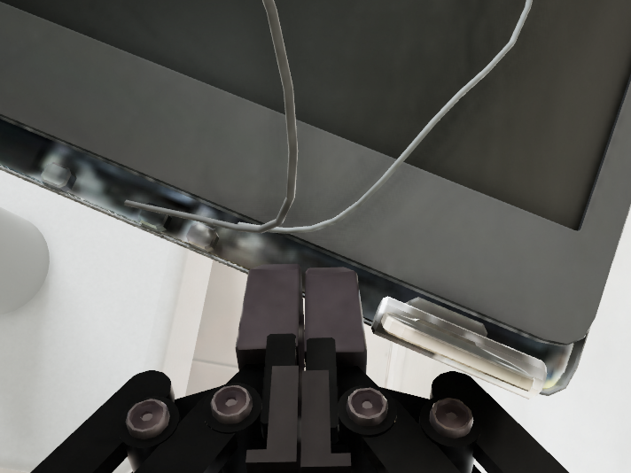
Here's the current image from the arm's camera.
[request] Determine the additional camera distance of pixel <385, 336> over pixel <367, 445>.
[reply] 0.9 inches
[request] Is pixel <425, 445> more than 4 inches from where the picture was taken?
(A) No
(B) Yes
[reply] A
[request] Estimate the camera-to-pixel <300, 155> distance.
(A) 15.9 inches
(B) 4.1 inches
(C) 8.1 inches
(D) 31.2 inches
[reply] B
